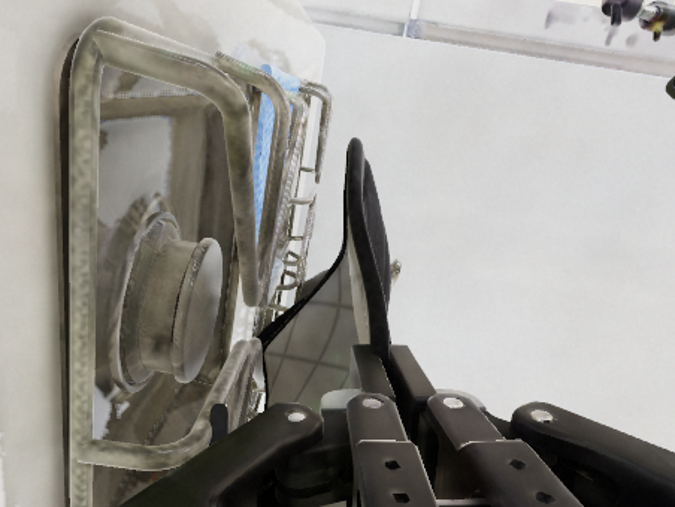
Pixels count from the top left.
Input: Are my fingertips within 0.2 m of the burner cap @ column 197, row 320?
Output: Yep.
